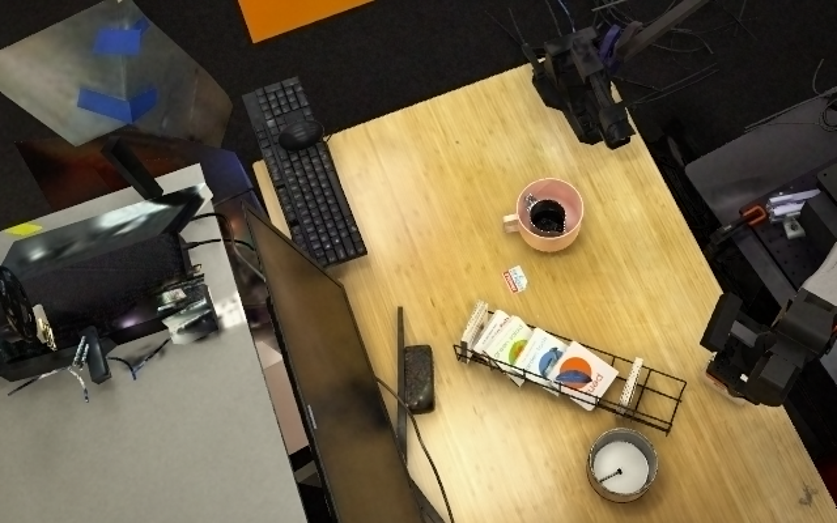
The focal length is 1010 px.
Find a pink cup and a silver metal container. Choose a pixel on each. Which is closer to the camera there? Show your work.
Pink cup: pixel (570, 202), depth ~ 195.1 cm
Silver metal container: pixel (614, 442), depth ~ 177.0 cm
Compare the depths: 177.0 < 195.1
Closer: silver metal container
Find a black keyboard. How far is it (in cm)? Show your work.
Pixel: (314, 170)
Edges: (273, 187), (333, 163)
Apparent size = sqrt((333 - 273)**2 + (187 - 163)**2) = 65 px
True size ~ 12.7 cm
Depth = focal length * true size / apparent size = 1010 * 12.7 / 65 = 197.3 cm
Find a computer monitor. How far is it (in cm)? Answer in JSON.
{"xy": [366, 434], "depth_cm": 159.6}
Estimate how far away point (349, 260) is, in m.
1.984
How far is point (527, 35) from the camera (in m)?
3.043
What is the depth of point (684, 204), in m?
2.735
